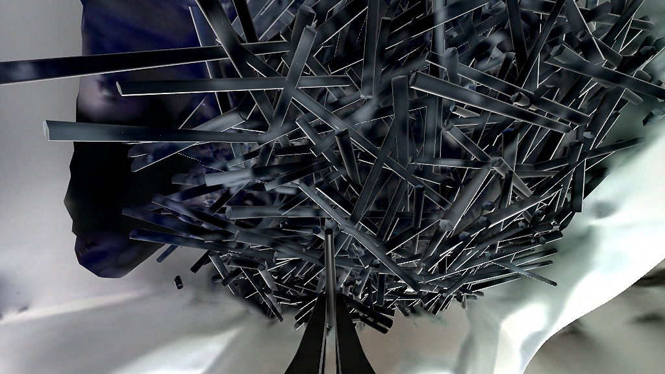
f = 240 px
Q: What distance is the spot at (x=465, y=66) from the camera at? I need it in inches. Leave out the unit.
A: 3.4
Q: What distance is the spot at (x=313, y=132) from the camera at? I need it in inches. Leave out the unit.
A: 3.4
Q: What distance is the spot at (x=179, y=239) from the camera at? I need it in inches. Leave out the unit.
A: 4.2
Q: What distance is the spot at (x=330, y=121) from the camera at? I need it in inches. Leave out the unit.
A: 3.2
